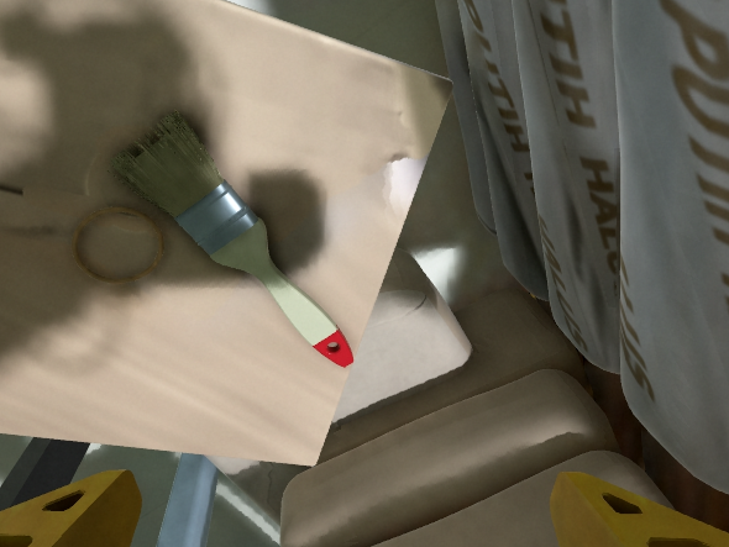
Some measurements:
> If I'm looking through this camera, how far away is the thin brown ring at (87,221), in mm? Tell me briefly.
Maybe 255 millimetres.
> Quick sanity check: pixel (101,482) more than 130 millimetres out from the camera?
No.
> Is the paint brush at (242,235) in front of pixel (414,264), as seen from the camera?
Yes.
> Find the distance between pixel (365,216) and the camera. Measure in mm. Answer in a sentence.
I'd say 280 millimetres.
